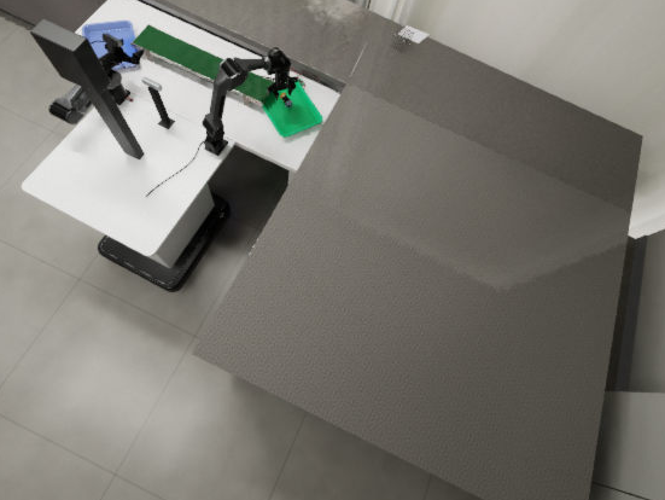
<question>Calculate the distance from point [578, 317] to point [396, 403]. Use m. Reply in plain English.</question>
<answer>roughly 0.92 metres</answer>
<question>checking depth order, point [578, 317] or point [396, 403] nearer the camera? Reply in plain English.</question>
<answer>Point [396, 403] sits closer.</answer>
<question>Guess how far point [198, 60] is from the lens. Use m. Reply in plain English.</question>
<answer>Looks like 1.81 metres.</answer>
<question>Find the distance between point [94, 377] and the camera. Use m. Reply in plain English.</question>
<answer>I'd say 1.96 metres.</answer>
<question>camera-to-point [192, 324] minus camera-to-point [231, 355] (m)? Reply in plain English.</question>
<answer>The gap is 0.81 metres.</answer>
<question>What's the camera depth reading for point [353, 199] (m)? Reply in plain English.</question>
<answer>That's 1.65 metres.</answer>
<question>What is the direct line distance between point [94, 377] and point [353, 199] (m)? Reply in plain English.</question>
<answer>That's roughly 1.76 metres.</answer>
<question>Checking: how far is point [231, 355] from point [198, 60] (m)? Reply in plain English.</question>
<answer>approx 1.48 metres</answer>
